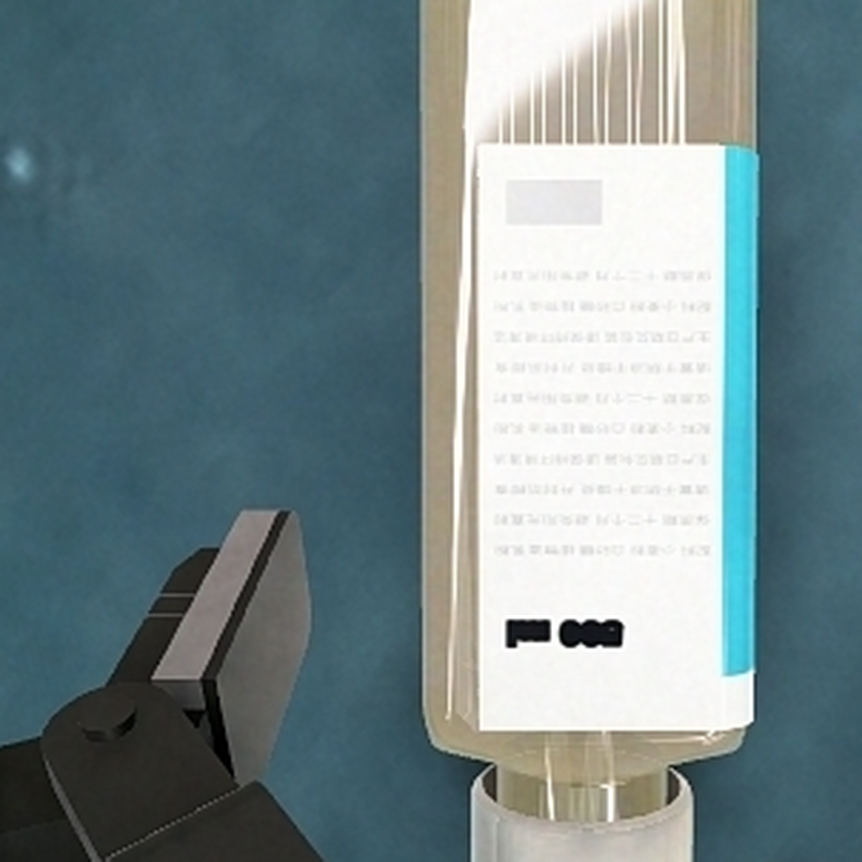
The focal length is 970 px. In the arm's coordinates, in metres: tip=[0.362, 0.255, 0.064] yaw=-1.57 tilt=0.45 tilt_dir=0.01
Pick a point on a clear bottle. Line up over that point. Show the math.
Clear bottle: pixel (603, 201)
Going straight down, the gripper lands at: (595, 529)
Offset right in the picture ≈ 0.001 m
Offset up in the picture ≈ 0.054 m
Picture right, in the arm's axes = (cos(yaw), sin(yaw)) = (cos(-1.57), sin(-1.57)) = (0.001, -1.000)
Picture up, in the arm's axes = (-sin(yaw), cos(yaw)) = (1.000, 0.001)
Move = offset right * picture right + offset up * picture up = 0.001 * (0.001, -1.000) + 0.054 * (1.000, 0.001) = (0.054, -0.001) m
Target = tip + move = (0.362, 0.255) + (0.054, -0.001) = (0.416, 0.254) m
Distance to move = sqrt(0.054^2 + (-0.001)^2) = 0.054 m
Lined up to begin with (within 0.02 m)? 0.054 >= 0.02, so no
